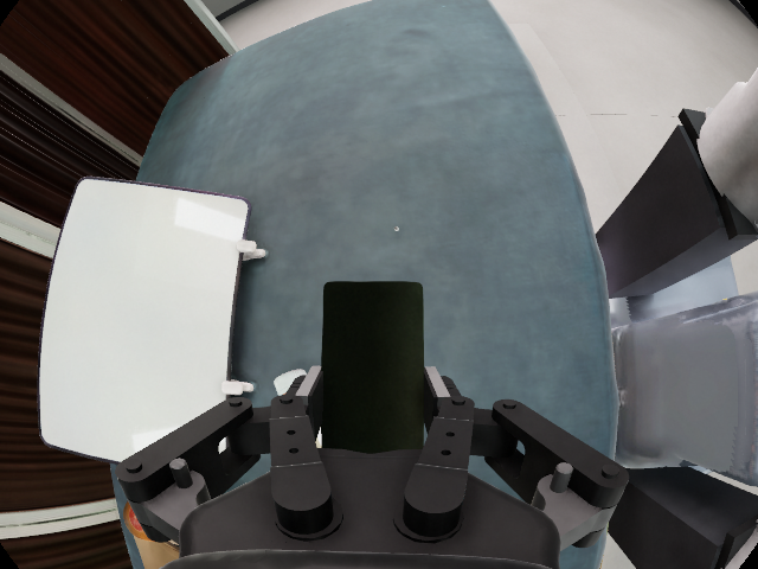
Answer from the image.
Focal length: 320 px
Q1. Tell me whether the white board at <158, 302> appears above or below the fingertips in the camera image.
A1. Above.

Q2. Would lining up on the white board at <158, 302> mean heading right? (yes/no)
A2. No.

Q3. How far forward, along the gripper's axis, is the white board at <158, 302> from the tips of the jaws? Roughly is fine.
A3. Roughly 12 centimeters.

